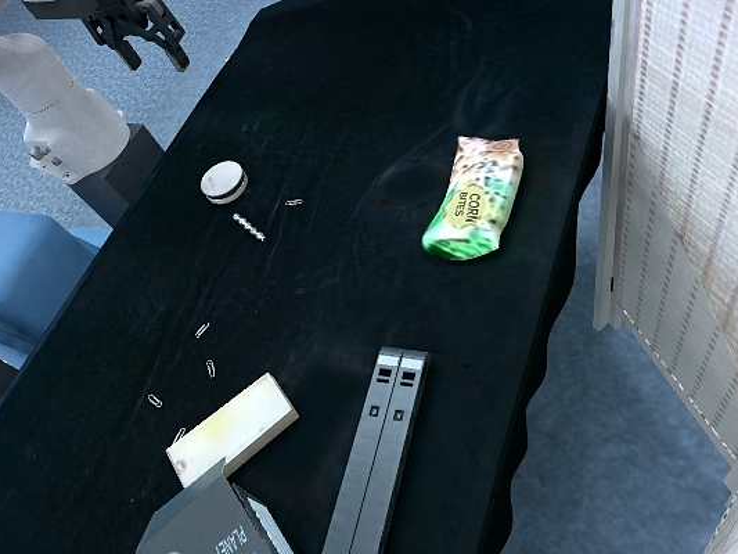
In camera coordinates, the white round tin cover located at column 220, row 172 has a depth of 39.0 in.
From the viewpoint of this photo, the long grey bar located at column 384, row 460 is 25.7 in away.
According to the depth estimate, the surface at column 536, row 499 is 49.6 in from the camera.
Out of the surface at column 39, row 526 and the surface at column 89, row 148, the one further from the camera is the surface at column 89, row 148.
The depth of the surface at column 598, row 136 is 38.1 in.
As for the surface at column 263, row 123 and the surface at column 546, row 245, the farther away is the surface at column 263, row 123.
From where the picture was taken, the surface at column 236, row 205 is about 38.3 in away.
